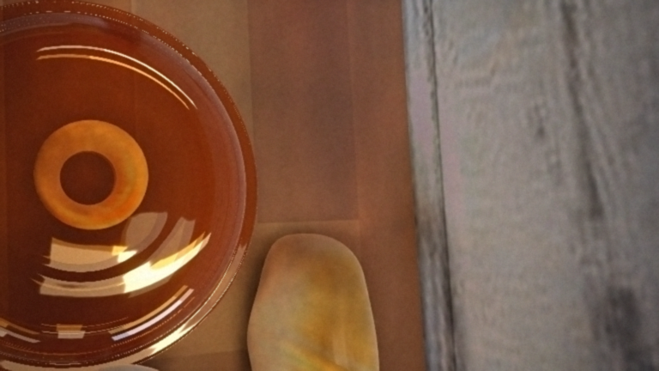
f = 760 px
How far away does point 402,317 sit from the point where this was shot?
A) 31 cm
B) 15 cm
C) 21 cm
D) 10 cm
-> C
distance camera point 274,370
A) 18 cm
B) 35 cm
-> A
Can you estimate how far point 269,185 is from point 385,281?
A) 2 cm
B) 7 cm
C) 3 cm
D) 4 cm
-> D
What's the camera depth reading for point 385,281?
A) 21 cm
B) 45 cm
-> A
Checking: how far is point 274,370 from point 356,80?
A) 5 cm
B) 8 cm
-> B
Tell me if point 356,80 is beyond 16 cm from the camera.
A) No
B) Yes
-> B
Depth reading at point 383,57?
A) 22 cm
B) 11 cm
C) 45 cm
D) 5 cm
-> A
